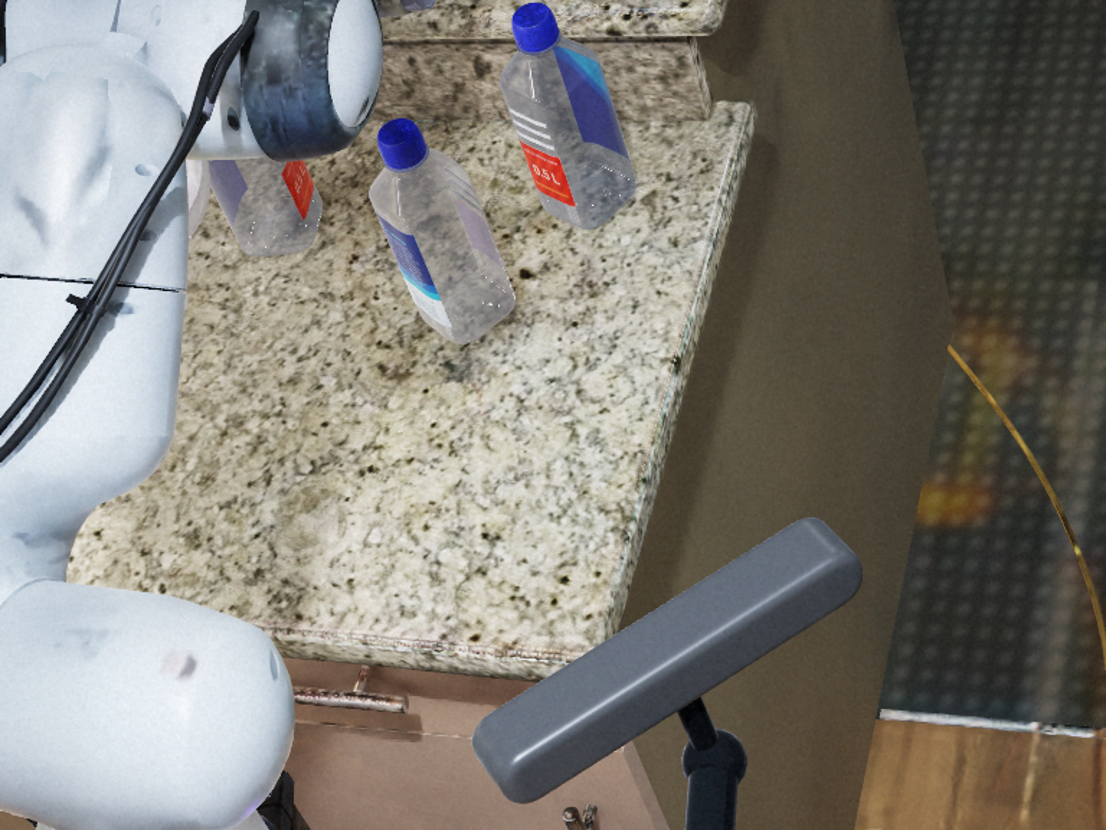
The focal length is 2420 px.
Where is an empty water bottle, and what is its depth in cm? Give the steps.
Location: (429, 224)
Endpoints: (397, 264), (489, 225)
Apparent span = sqrt((489 - 397)^2 + (264 - 225)^2) = 100 px
True span: about 7.2 cm
Depth = focal length * true span / apparent span = 2420 * 7.2 / 100 = 174.2 cm
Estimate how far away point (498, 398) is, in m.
1.68
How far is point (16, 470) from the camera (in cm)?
107.8
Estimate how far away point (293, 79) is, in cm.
113.6
